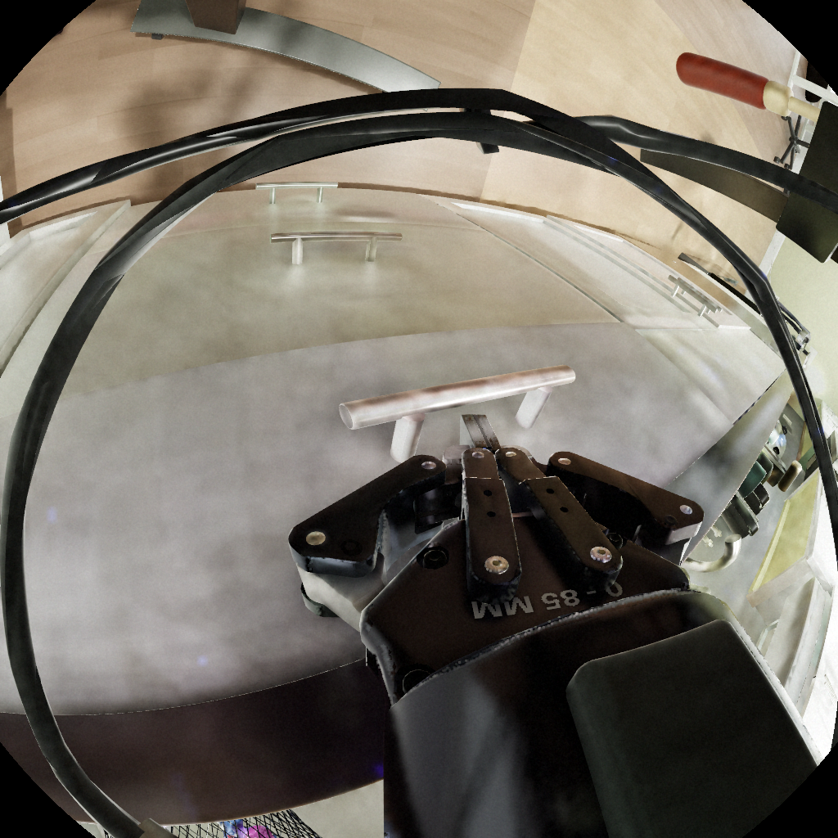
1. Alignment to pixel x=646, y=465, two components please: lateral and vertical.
right: 12.0cm and down: 3.1cm
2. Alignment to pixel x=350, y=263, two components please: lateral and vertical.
left: 8.2cm and up: 8.2cm
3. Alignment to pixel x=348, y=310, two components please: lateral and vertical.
left: 7.2cm and up: 4.6cm
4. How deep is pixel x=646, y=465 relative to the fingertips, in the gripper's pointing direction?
1.0cm
